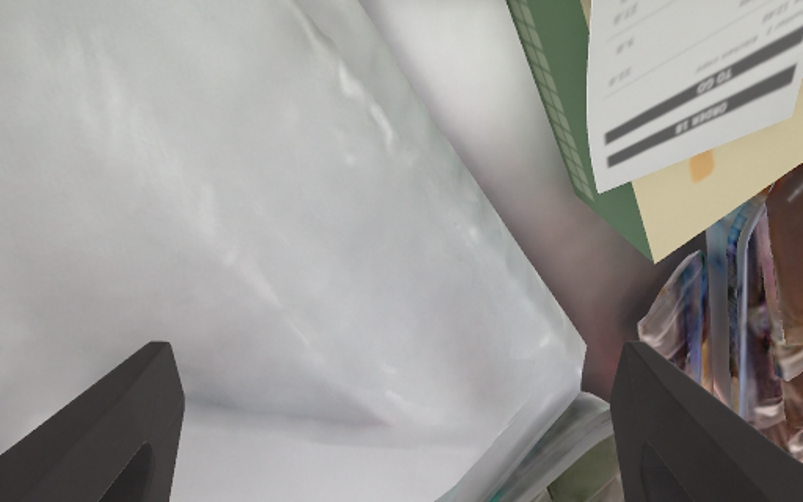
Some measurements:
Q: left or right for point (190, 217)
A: left
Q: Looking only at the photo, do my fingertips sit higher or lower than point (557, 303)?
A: Lower.
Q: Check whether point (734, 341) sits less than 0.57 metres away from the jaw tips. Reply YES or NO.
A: YES.
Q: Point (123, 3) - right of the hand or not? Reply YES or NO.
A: NO.
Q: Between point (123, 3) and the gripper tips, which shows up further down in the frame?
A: The gripper tips.
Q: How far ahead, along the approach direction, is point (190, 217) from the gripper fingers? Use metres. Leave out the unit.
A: 0.072
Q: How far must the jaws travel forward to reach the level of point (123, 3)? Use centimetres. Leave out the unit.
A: 8.7
